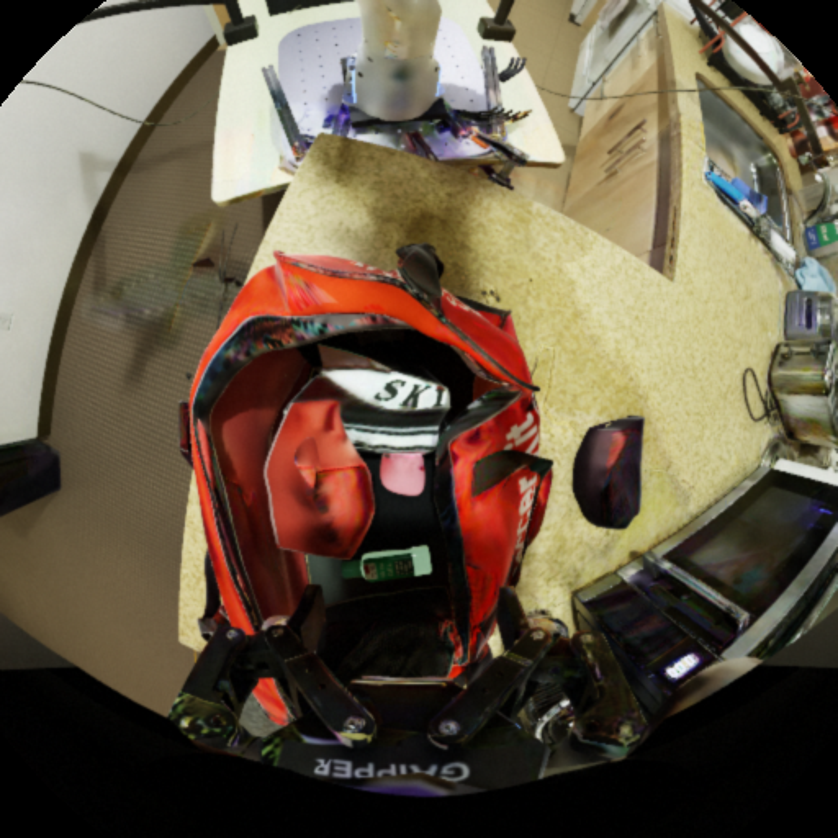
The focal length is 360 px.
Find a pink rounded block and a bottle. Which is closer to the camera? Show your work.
Pink rounded block: at (400, 482), depth ≈ 34.6 cm
Bottle: at (408, 560), depth ≈ 42.9 cm
Compare the depths: 34.6 < 42.9
Closer to the camera: pink rounded block
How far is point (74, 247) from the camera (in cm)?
95.3
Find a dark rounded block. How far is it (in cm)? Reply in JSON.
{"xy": [616, 447], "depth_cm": 41.7}
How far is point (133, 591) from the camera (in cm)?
125.0
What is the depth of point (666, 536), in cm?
50.9
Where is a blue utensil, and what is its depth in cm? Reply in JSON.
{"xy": [743, 203], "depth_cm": 43.6}
